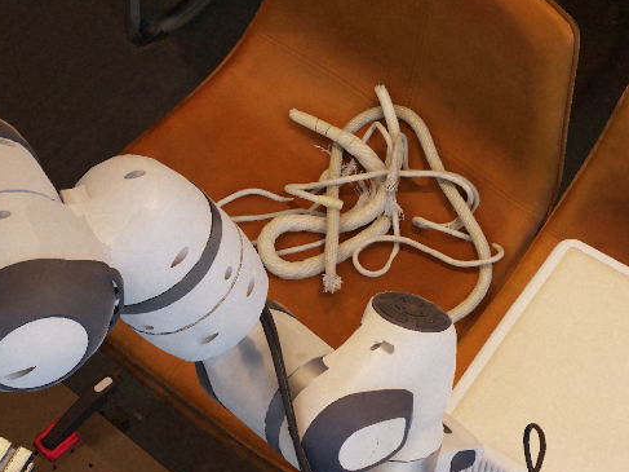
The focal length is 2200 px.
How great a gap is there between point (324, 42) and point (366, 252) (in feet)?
0.830

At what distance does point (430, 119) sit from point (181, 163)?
0.284m

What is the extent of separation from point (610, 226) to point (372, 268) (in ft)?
0.869

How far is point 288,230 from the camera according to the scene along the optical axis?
2.456 meters

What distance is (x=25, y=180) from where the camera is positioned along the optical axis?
1524 mm

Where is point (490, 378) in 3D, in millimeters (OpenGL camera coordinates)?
(171, -138, -2144)

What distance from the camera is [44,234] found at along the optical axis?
58.76 inches

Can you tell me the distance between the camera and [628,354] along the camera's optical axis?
2162mm

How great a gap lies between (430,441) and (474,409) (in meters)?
0.248

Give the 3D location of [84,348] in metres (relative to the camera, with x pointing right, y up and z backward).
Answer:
(-0.156, -0.076, -1.495)

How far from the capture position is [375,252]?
7.994ft

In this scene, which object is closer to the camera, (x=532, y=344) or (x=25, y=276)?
(x=25, y=276)

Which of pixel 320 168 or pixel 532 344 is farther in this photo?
pixel 320 168

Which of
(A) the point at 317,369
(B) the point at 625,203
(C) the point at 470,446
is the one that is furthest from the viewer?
(B) the point at 625,203

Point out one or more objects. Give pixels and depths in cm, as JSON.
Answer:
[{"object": "white cord", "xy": [393, 171], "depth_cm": 243.1}, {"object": "braided white rope", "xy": [453, 201], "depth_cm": 242.8}, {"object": "thick white rope", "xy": [317, 261], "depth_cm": 241.7}]

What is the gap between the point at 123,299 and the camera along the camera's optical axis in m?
1.524

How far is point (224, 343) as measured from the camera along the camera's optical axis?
5.349ft

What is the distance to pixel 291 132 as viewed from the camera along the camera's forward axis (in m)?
2.522
